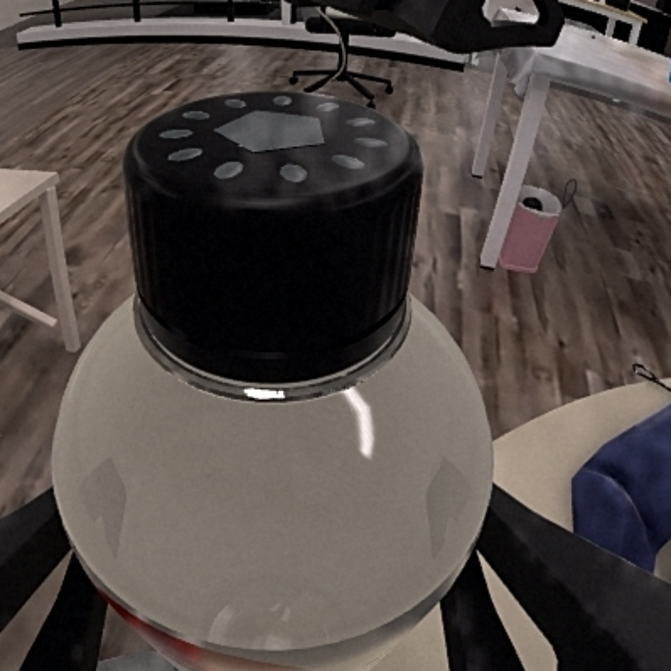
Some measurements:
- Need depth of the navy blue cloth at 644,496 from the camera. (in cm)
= 29.7
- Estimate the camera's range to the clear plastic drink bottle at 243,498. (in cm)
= 5.1
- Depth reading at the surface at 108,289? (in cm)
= 148.2
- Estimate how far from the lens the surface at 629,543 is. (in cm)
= 27.9
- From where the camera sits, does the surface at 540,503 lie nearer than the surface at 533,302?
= yes
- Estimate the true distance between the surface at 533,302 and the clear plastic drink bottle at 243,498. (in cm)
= 169.7
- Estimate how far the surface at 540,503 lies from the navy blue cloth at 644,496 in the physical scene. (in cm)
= 7.4
